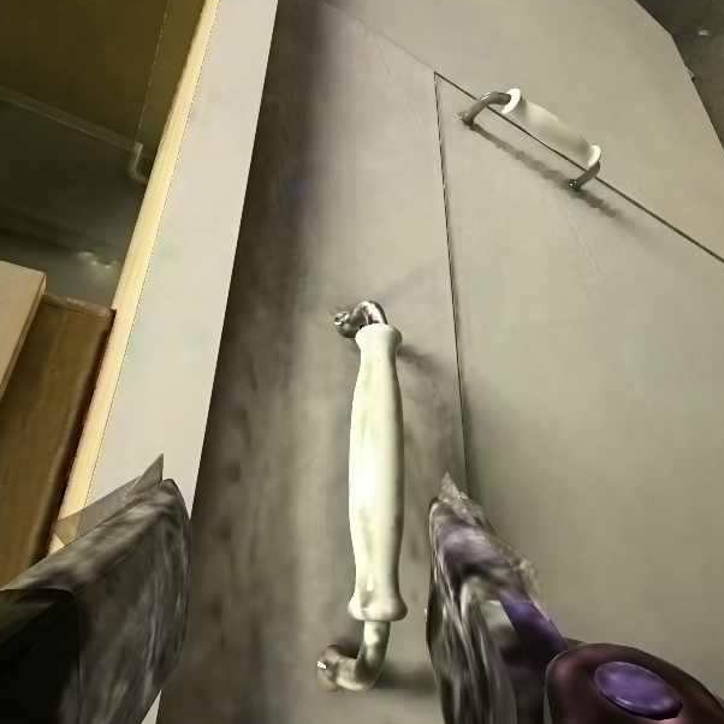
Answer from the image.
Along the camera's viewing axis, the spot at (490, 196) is 13.1 inches out.
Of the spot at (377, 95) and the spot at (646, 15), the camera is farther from the spot at (646, 15).
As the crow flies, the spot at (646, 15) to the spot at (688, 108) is 9.8 inches.
